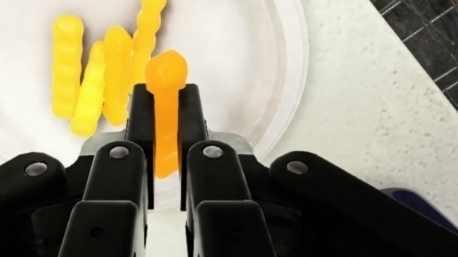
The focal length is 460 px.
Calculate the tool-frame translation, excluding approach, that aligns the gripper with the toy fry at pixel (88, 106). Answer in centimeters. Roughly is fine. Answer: left: 4 centimeters, down: 3 centimeters
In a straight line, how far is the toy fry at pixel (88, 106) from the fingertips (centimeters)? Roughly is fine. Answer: 8 centimeters
